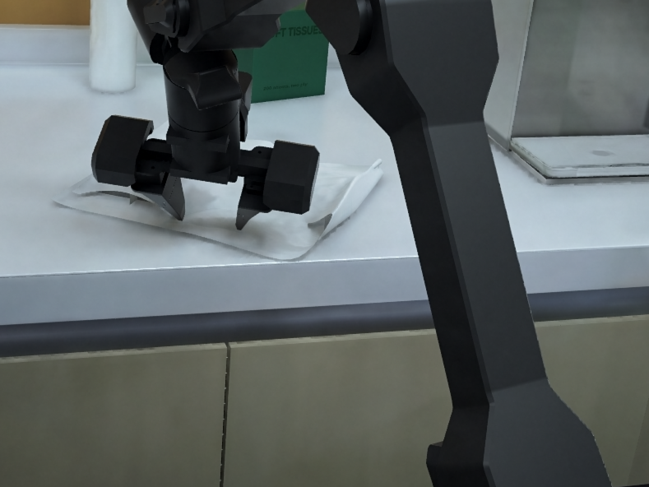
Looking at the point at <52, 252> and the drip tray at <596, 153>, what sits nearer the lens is the point at <52, 252>.
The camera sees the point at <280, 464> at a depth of 104.8 cm.
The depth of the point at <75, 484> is 99.3 cm.
